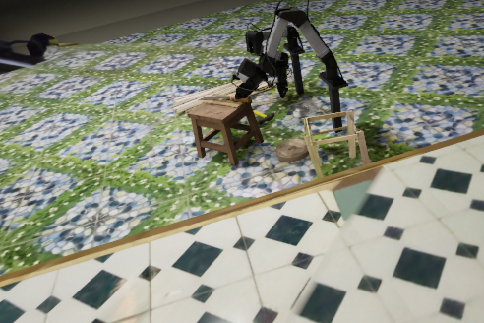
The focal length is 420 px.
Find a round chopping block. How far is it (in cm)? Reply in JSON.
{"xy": [291, 154], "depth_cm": 211.9}
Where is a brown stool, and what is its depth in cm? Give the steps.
Position in the image: (214, 120)
Opposite edges: (194, 140), (258, 125)
Size in the image = sqrt((258 - 194)**2 + (140 - 125)**2) = 66 px
Real size ~ 34.8 cm
Depth = focal length * real size / size in the image = 420 * 34.8 / 66 = 221.5 cm
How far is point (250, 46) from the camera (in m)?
2.453
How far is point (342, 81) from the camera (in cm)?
206.9
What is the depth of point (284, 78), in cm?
257.7
